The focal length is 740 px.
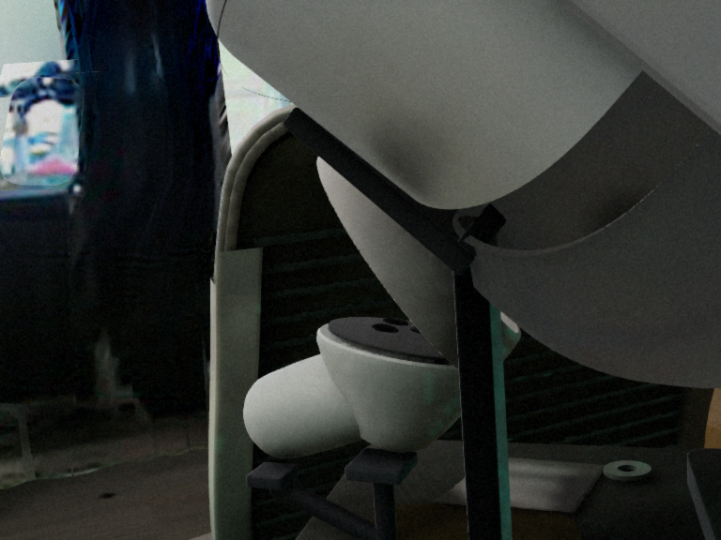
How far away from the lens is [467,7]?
128mm

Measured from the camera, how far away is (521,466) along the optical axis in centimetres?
33.5

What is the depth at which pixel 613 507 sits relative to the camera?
0.971 ft

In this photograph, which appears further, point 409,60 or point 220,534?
point 220,534

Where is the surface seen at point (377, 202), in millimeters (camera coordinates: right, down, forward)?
(4, -16, 180)

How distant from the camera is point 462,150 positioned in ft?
0.45

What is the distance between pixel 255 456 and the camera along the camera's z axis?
522 mm

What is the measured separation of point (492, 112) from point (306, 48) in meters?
0.04

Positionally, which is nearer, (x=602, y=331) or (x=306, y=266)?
(x=602, y=331)

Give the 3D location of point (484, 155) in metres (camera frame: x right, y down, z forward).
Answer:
(0.022, -0.021, 0.134)

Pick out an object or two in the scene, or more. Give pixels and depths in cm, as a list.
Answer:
- washer (645, 472): 31.8 cm
- white rectangular sheet (544, 478): 32.1 cm

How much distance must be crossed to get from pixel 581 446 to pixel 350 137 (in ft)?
0.84

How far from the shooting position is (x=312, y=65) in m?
0.15

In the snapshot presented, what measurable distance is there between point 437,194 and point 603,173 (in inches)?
1.26

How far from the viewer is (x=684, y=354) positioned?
0.13 meters

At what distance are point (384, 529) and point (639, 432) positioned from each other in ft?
1.52

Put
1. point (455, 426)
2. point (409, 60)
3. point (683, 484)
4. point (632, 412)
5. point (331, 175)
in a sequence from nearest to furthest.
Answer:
point (409, 60) < point (331, 175) < point (683, 484) < point (455, 426) < point (632, 412)

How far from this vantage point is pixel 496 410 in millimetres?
193
